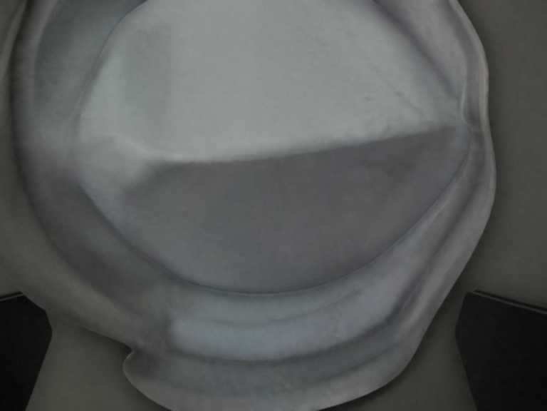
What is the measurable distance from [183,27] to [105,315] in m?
0.050

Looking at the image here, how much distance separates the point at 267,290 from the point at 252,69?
0.044m

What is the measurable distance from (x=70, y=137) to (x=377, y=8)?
54 millimetres

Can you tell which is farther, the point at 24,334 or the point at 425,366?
the point at 425,366

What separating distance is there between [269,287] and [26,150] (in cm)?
5.0

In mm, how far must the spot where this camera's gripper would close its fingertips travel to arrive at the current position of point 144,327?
20

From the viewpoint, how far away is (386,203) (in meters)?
0.103

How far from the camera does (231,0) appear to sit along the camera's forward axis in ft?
0.324

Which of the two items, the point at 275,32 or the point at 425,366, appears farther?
the point at 425,366

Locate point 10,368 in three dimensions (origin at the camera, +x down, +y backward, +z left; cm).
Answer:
(2.5, -9.3, 4.1)

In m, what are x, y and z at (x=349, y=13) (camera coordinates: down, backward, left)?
(-0.032, -0.099, -0.013)

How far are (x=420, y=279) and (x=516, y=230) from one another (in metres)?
0.021

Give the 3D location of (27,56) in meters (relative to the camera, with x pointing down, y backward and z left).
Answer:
(-0.022, -0.090, 0.037)

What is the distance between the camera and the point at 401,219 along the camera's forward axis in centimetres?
10.7

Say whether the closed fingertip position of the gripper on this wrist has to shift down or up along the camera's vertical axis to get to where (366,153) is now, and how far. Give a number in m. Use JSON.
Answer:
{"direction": "up", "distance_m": 0.027}

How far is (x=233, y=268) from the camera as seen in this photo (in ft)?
0.362

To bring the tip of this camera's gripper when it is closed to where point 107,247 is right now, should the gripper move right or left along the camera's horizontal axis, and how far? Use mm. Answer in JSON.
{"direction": "left", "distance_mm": 25}

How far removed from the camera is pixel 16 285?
89 mm

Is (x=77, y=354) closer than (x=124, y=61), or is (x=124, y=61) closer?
(x=124, y=61)

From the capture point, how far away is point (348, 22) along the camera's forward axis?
0.324ft

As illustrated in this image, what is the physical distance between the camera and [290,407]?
0.111 m

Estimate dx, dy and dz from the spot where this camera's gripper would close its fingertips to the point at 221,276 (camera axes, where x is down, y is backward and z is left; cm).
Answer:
(-0.5, -0.5, 0.6)

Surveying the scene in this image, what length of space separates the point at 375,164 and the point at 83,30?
0.051 m

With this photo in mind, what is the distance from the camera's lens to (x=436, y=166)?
9.9cm

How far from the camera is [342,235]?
10.8 centimetres
